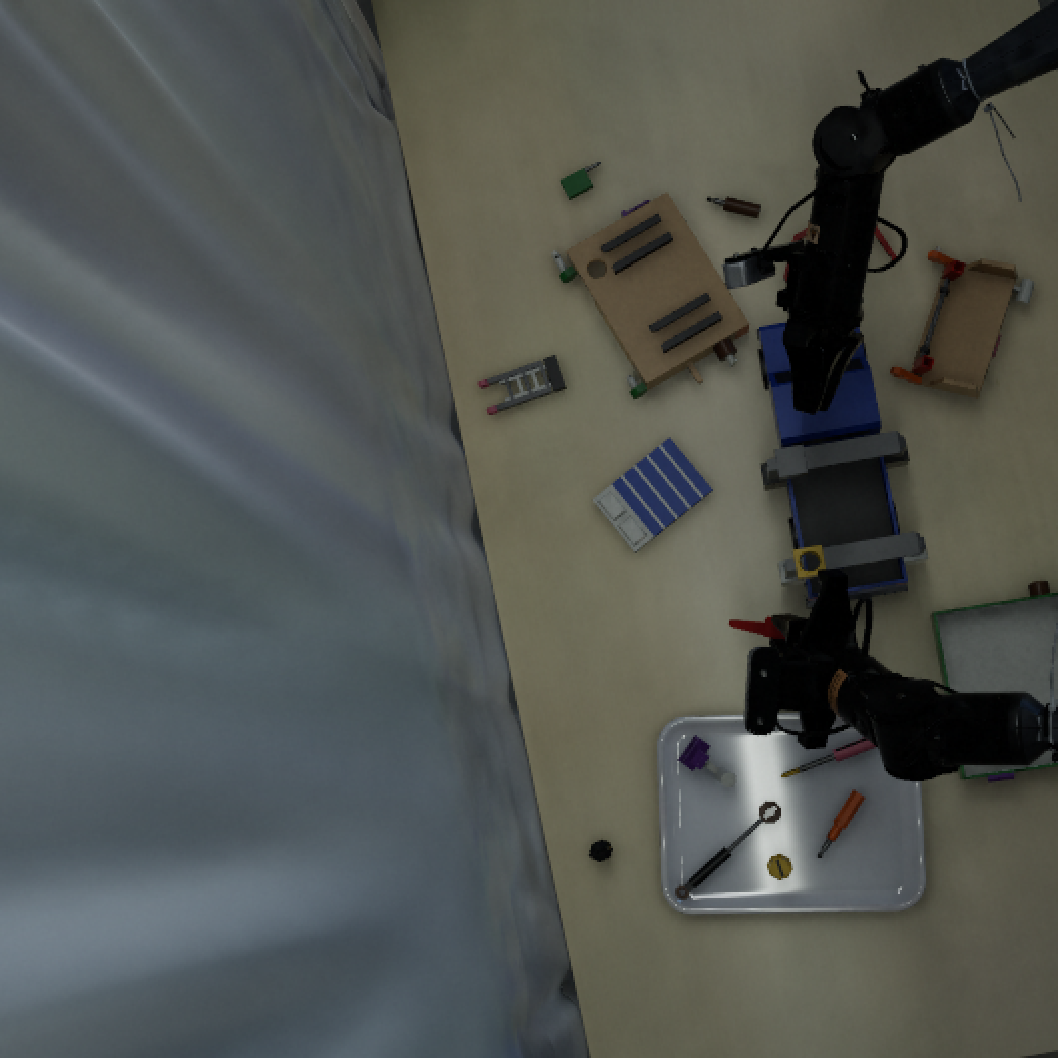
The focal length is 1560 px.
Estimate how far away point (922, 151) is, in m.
1.645
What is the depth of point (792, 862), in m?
1.563
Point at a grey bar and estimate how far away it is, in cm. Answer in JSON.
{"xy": [842, 560], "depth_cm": 148.8}
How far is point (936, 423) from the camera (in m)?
1.607
